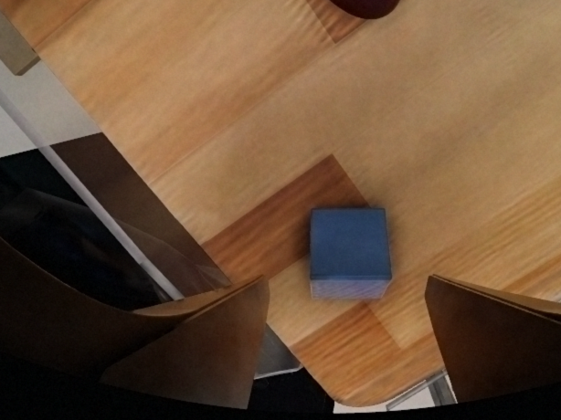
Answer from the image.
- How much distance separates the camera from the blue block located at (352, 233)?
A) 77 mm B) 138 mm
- B
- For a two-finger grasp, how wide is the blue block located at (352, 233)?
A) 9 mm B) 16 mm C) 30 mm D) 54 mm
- C
